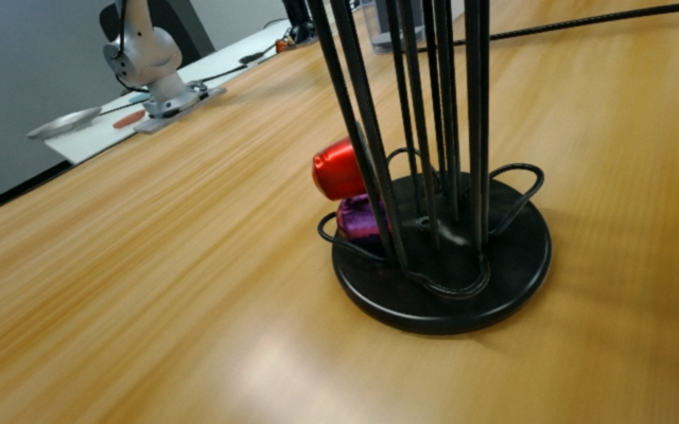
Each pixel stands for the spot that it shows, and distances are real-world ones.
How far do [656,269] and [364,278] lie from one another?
0.392 feet

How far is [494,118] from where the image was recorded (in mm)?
238

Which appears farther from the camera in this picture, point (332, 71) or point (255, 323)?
point (255, 323)

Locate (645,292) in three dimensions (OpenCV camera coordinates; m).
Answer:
(0.119, 0.031, 0.114)

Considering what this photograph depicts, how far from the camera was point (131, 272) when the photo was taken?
22.9cm

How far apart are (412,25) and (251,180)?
0.746 ft

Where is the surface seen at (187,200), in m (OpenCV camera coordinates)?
(-0.153, -0.011, 0.294)

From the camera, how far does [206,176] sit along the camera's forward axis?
32.5 cm

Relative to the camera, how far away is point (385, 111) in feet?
1.021

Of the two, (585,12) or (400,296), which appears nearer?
(400,296)

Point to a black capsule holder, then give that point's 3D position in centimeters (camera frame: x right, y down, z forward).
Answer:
(494, 242), at (7.4, 1.4, 14.0)

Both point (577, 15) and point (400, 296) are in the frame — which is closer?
point (400, 296)

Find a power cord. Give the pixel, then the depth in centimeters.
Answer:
(522, 33), 33.4 centimeters

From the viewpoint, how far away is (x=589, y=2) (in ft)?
1.227

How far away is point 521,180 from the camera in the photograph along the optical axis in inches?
6.98

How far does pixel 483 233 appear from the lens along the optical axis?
13.7 cm

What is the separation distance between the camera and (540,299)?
0.123 meters

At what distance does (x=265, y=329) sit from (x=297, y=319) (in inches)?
0.70

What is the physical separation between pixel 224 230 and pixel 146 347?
93 millimetres
